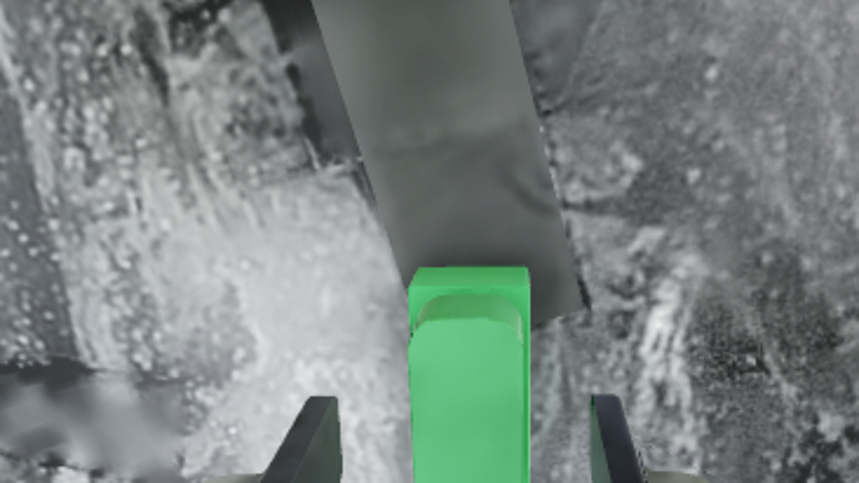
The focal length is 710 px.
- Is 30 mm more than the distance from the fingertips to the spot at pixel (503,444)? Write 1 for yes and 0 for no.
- 1
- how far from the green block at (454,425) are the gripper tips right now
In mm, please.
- about 9 mm
